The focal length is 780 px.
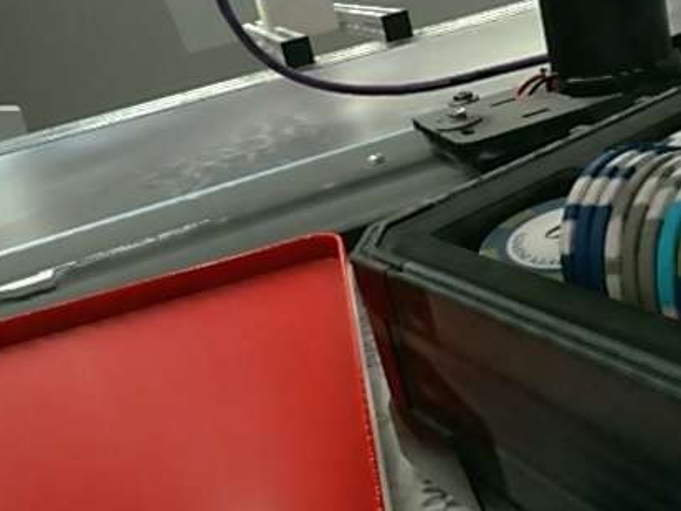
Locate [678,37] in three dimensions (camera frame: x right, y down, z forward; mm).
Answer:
(174, -113, 377)

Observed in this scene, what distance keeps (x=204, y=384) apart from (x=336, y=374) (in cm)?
4.3

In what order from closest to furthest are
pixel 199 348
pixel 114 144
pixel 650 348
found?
1. pixel 650 348
2. pixel 199 348
3. pixel 114 144

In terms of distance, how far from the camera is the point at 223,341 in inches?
10.49

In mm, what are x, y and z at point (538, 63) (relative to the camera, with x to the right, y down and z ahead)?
(127, -124, 487)

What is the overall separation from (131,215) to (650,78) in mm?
278

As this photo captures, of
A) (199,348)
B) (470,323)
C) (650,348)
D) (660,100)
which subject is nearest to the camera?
(650,348)

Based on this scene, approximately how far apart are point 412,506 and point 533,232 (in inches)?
2.48

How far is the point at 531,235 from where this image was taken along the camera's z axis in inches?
6.21

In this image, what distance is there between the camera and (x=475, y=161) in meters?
0.35

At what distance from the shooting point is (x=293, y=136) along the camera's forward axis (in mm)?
522

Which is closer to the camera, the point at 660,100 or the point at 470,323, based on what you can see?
the point at 470,323

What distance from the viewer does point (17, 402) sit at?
268mm

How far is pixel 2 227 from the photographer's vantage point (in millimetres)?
491

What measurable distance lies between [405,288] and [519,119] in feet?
0.78

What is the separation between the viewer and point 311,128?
20.92 inches

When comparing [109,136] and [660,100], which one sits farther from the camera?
[109,136]

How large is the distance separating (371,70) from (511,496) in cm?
59.4

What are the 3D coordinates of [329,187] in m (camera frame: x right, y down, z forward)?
(-0.005, -0.034, 0.391)

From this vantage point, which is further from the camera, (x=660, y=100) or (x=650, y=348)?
(x=660, y=100)

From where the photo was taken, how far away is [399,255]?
0.15 meters

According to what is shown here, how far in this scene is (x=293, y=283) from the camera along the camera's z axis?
29.5cm

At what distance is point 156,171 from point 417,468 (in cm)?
39.3
